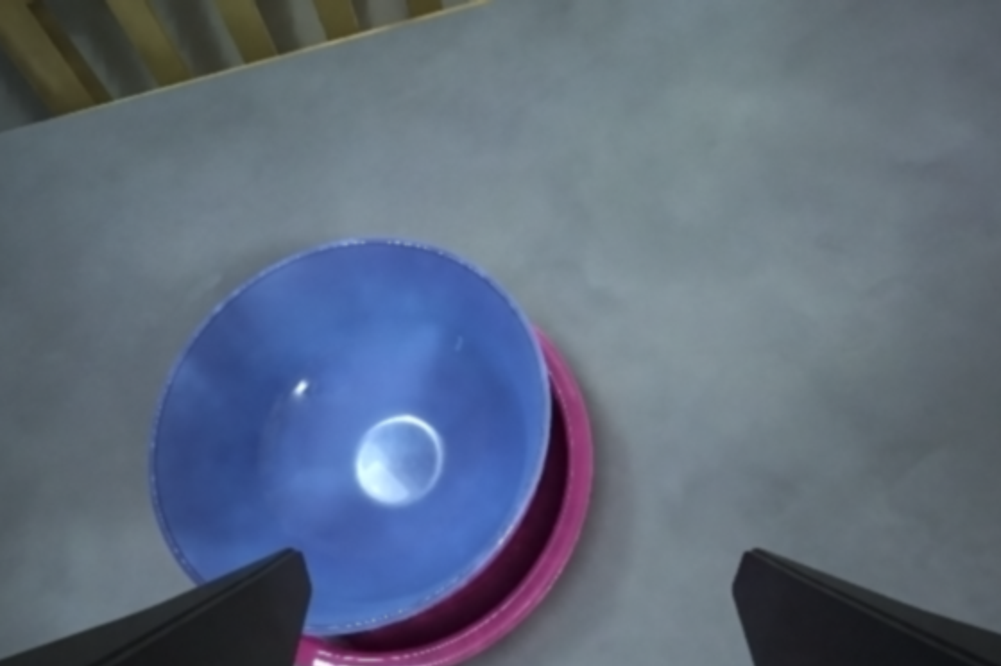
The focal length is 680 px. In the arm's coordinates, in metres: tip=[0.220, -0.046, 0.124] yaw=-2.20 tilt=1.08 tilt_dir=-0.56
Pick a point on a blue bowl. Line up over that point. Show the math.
Blue bowl: pixel (412, 459)
Where the gripper would land: (570, 622)
Error right in the picture: about -0.066 m
Error up in the picture: about 0.068 m
Picture right, in the arm's axes = (cos(yaw), sin(yaw)) = (cos(-2.20), sin(-2.20)) = (-0.589, -0.808)
Picture up, in the arm's axes = (-sin(yaw), cos(yaw)) = (0.808, -0.589)
Move = error right * picture right + error up * picture up = -0.066 * (-0.589, -0.808) + 0.068 * (0.808, -0.589) = (0.094, 0.013) m
New position = tip + move = (0.220, -0.046) + (0.094, 0.013) = (0.314, -0.033) m
Length of the move = sqrt(0.094^2 + 0.013^2) = 0.095 m
Lined up to begin with (within 0.02 m)? 0.095 >= 0.02, so no
